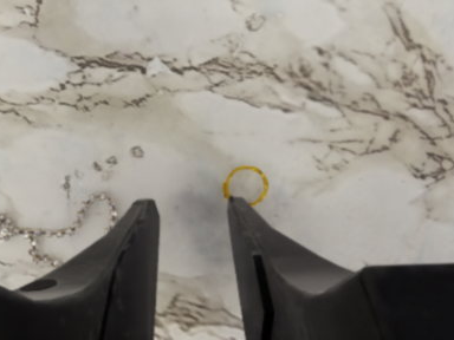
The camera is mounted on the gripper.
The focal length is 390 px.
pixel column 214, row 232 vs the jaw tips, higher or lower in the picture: Lower
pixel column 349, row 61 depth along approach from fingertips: 5 centimetres
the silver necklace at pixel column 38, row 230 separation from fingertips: 8 centimetres
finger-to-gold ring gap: 3 centimetres
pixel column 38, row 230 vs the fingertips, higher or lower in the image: Lower
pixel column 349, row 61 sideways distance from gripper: Right: 6 centimetres
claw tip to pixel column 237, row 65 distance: 6 centimetres
